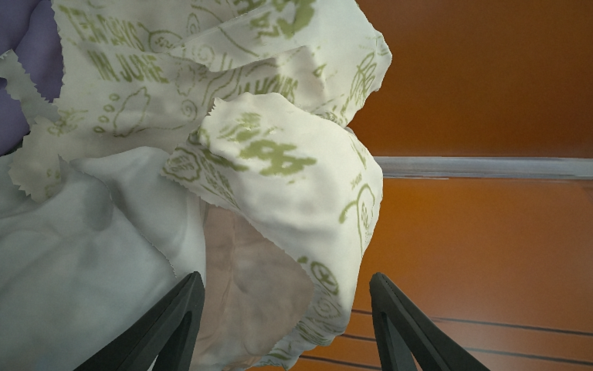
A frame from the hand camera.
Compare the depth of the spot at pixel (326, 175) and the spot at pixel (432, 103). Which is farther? The spot at pixel (432, 103) sits farther back.
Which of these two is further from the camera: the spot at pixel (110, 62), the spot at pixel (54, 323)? The spot at pixel (110, 62) sits farther back.
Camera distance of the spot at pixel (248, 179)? It's roughly 0.074 metres from the lens.
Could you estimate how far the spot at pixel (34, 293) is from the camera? About 0.076 metres.
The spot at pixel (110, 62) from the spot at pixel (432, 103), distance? Looks like 0.533 metres.
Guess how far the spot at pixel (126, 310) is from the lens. Somewhere near 0.090 metres.
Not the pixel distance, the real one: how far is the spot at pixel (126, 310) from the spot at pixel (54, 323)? Around 0.019 metres, point to point.
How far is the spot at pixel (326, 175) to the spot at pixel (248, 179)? About 0.027 metres, straight-line.
